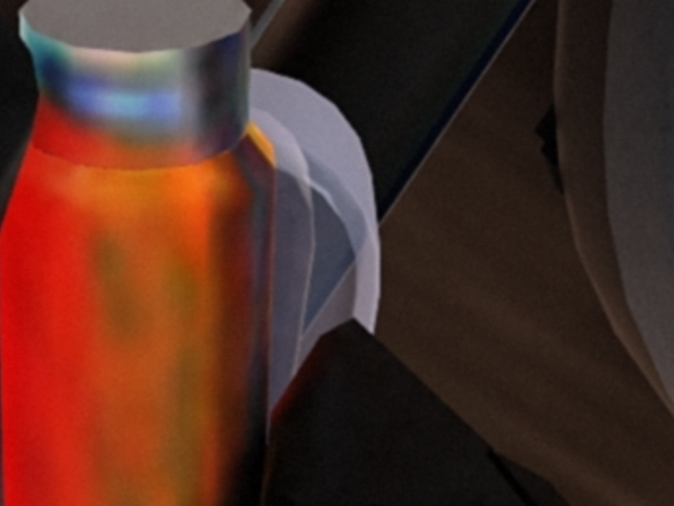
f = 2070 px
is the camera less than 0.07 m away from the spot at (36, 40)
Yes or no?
No.
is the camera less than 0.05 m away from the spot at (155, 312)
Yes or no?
No.
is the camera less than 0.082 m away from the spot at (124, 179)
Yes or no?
No.
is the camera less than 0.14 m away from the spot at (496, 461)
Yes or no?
Yes.
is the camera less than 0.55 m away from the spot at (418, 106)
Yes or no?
Yes.
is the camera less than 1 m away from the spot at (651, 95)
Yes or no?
Yes.
